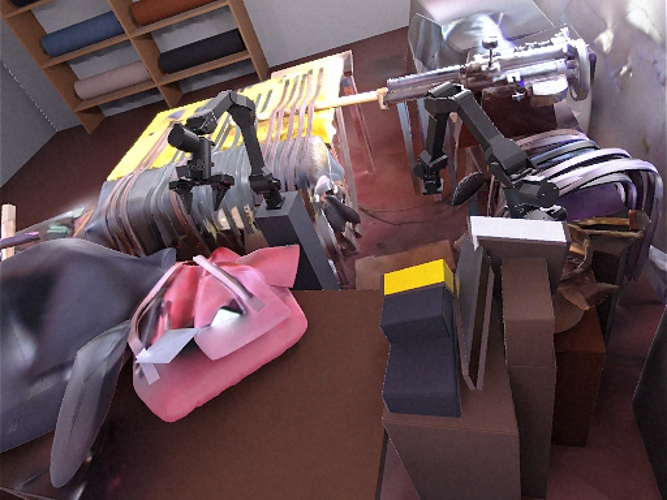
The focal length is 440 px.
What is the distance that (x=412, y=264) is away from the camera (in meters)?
2.300

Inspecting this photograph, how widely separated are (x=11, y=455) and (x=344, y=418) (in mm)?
1000

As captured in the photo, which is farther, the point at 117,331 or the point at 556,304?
the point at 117,331

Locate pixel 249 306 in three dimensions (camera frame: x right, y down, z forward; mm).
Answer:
(-232, 156, 1202)

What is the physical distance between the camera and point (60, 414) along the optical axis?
117.4cm

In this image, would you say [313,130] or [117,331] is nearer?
[117,331]

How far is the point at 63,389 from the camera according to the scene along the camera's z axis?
3.943ft

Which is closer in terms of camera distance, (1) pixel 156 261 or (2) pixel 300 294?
(2) pixel 300 294

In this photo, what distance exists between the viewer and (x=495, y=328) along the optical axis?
38.05 inches

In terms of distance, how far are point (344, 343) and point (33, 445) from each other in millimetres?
951

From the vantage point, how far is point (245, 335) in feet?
3.749

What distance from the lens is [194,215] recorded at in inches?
76.15

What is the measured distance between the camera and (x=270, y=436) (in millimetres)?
1062

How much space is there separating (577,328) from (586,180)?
0.397m

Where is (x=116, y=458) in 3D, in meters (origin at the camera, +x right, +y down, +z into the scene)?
(-0.569, 0.549, 1.145)

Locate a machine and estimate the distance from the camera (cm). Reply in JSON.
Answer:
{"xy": [513, 76], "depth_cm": 145.6}

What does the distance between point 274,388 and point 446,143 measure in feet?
4.815

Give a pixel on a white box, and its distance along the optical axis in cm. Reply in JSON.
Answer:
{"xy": [556, 233], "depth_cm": 86.4}

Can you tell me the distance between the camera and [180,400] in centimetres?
110.4
